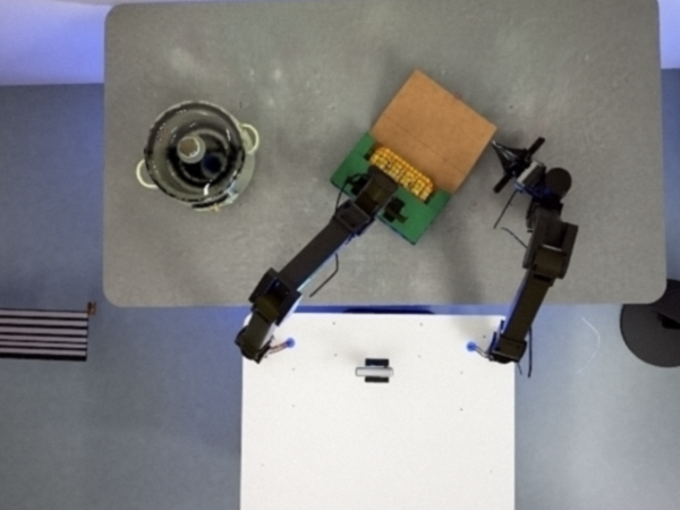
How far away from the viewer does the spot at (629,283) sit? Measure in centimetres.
193 centimeters

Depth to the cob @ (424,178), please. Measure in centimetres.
193 centimeters

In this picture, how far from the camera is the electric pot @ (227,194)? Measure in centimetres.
189 centimeters

